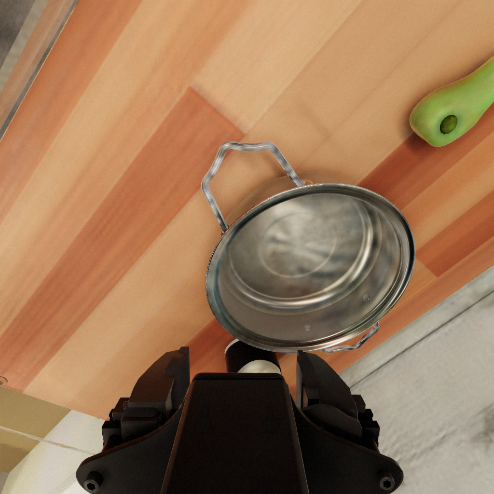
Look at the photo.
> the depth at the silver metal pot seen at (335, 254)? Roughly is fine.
20cm
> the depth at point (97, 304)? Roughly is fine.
20cm
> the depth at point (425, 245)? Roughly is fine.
20cm
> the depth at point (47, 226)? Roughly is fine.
17cm
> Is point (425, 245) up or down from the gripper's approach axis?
up
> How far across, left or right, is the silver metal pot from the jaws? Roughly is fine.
5cm to the right
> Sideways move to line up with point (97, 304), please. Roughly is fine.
8cm to the left
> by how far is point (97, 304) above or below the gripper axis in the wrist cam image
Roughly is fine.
2cm up
